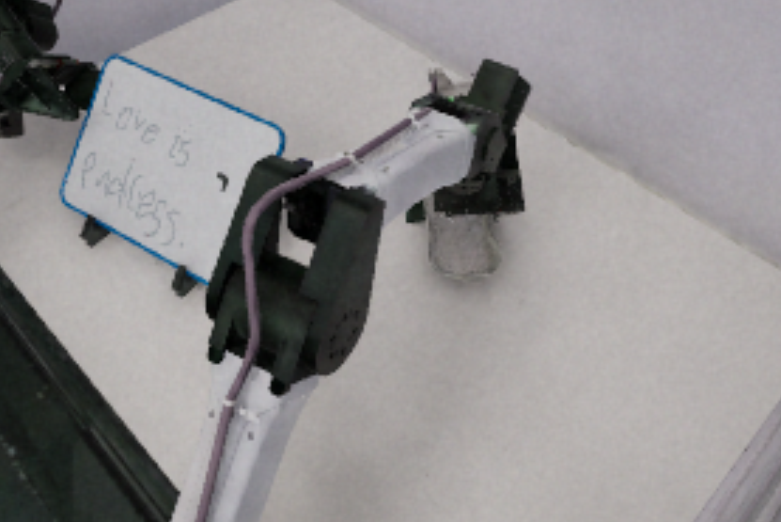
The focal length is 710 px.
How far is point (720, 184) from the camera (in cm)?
95.9
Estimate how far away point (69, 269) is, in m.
0.892
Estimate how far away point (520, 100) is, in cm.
72.6
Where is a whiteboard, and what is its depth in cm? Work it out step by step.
Position in the image: (170, 204)
Edge pixels: (127, 240), (202, 90)
Apparent size = √((202 - 127)² + (240 - 90)²) = 168 px
True size ≈ 21.5 cm
Depth = focal length · true size / apparent size = 710 · 21.5 / 168 = 90.9 cm
